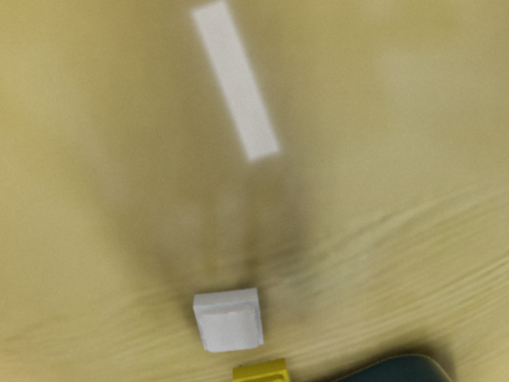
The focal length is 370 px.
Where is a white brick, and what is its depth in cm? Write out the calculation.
Location: (240, 314)
Endpoints: (198, 324), (261, 317)
Apparent size = sqrt((261 - 198)^2 + (324 - 317)^2) = 63 px
Physical size ≈ 3.1 cm
Distance = focal length * physical size / apparent size = 370 * 3.1 / 63 = 18.2 cm
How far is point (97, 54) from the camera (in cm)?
13.2
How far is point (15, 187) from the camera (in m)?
0.155
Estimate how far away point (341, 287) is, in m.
0.178
